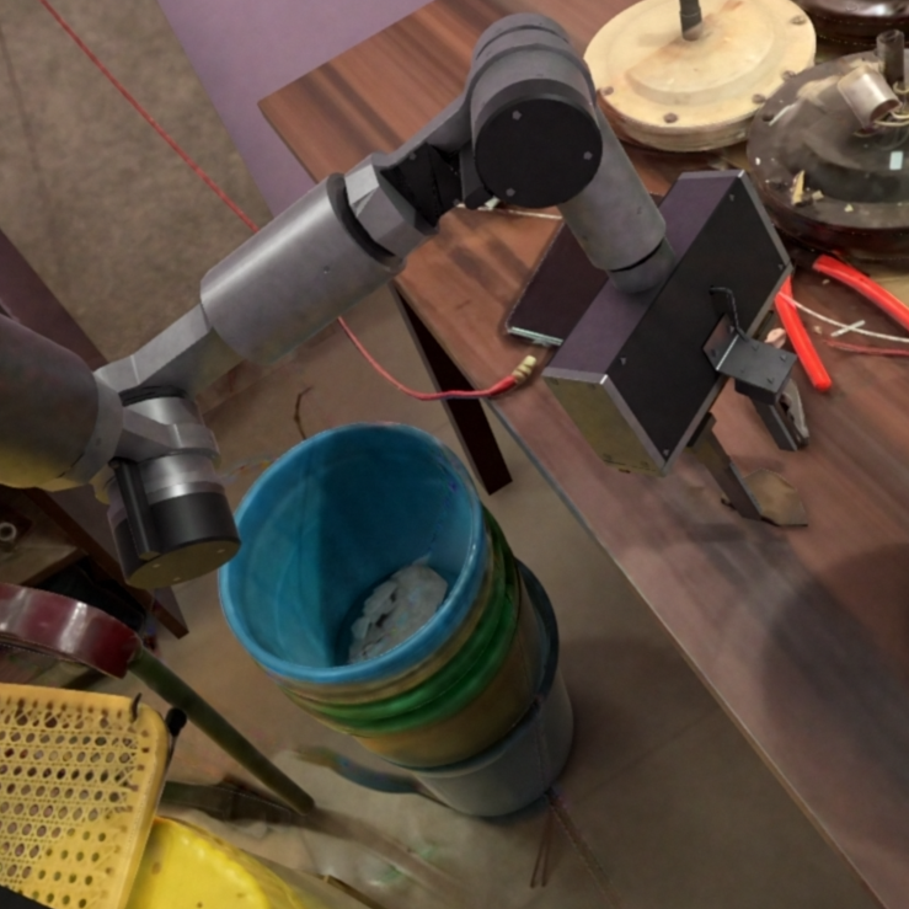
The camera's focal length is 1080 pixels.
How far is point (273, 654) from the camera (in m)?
1.01
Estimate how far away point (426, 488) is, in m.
1.12
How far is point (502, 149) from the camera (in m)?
0.45
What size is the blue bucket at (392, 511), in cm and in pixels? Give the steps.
Physical span: about 26.3 cm
Opposite edges: (253, 657), (456, 455)
Span in the image = sqrt((456 - 253)^2 + (657 - 455)^2) = 286 px
